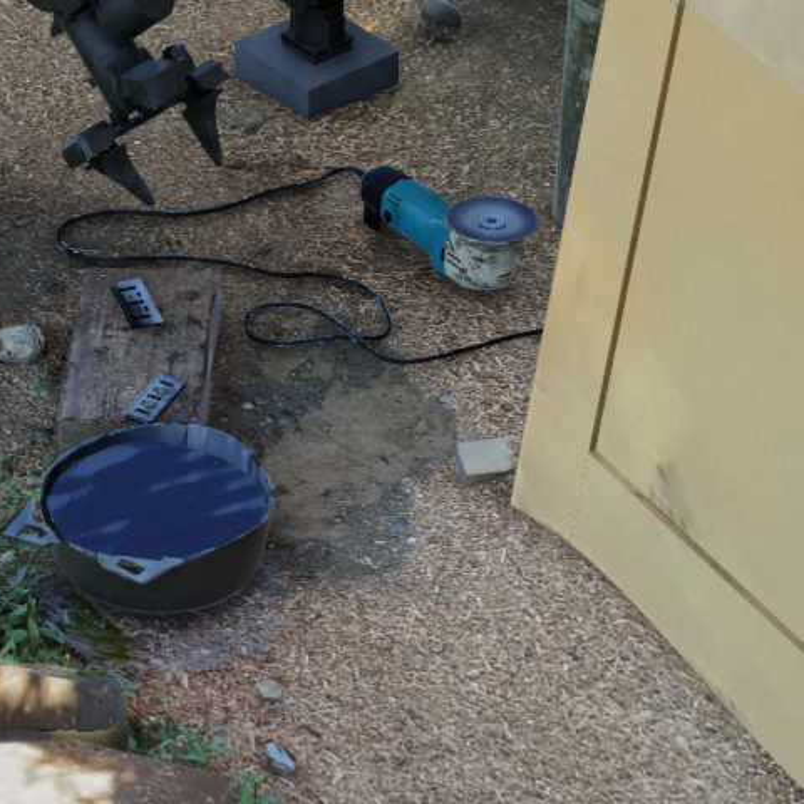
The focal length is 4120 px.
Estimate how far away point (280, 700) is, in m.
3.958
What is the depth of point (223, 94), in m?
4.915
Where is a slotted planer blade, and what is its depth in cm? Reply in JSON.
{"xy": [146, 402], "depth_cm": 428.5}
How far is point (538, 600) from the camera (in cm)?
404.1
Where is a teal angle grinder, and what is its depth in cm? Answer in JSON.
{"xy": [396, 200], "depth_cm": 458.1}
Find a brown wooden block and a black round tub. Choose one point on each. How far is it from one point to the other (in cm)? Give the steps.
Brown wooden block: pixel (136, 355), depth ≈ 435.6 cm
Black round tub: pixel (190, 553), depth ≈ 407.0 cm
Offset across the image ≈ 20.6 cm
Depth offset = 435.6 - 407.0 = 28.6 cm
Straight-line distance = √(offset across the image² + depth offset²) = √(20.6² + 28.6²) = 35.2 cm
